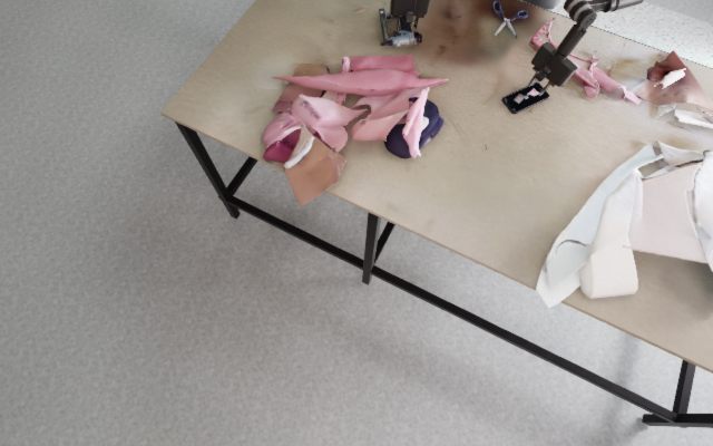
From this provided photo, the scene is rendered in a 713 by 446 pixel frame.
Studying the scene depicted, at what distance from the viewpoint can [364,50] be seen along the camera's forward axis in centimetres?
176.4

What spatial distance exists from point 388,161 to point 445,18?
73.9 centimetres

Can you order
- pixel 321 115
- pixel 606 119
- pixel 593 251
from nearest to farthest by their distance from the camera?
pixel 593 251
pixel 321 115
pixel 606 119

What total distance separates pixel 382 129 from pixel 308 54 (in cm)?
51.3

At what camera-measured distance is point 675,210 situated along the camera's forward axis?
4.507ft

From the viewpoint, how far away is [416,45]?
175.9 cm

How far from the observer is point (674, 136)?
1.619 m

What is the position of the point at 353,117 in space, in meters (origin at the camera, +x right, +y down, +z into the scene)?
(-0.010, -0.374, 1.572)

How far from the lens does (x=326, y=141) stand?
1539mm

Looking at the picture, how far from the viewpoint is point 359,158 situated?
5.125 ft

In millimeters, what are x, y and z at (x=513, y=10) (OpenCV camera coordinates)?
(660, -895, 1865)

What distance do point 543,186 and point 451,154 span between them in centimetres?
33.1

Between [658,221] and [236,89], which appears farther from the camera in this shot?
[236,89]

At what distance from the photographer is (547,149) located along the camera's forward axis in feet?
5.210

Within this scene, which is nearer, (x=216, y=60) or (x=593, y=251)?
(x=593, y=251)

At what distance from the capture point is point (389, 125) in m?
1.500

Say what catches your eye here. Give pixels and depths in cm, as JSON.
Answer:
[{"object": "folded pink offcut", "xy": [326, 125], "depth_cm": 155.1}, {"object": "black smartphone", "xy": [515, 108], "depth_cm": 164.6}, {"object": "pale folded material", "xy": [592, 251], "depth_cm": 135.0}]

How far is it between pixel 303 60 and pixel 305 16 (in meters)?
0.240
